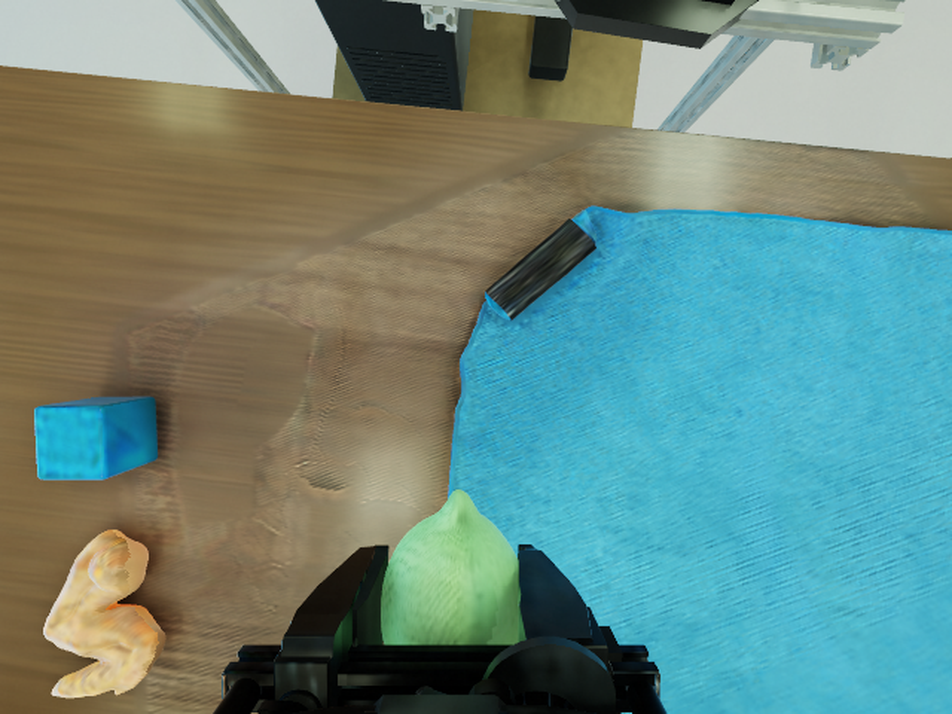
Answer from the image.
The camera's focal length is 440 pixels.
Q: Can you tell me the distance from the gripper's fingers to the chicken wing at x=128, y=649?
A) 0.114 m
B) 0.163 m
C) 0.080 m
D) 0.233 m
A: B
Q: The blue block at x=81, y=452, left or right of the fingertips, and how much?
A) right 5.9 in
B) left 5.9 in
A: B
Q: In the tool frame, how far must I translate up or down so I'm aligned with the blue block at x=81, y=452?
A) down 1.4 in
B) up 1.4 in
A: B
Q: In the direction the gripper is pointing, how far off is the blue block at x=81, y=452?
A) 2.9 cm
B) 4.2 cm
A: A
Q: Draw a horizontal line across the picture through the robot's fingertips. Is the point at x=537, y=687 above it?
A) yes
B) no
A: B
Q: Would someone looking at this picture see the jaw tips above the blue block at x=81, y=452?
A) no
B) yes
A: A
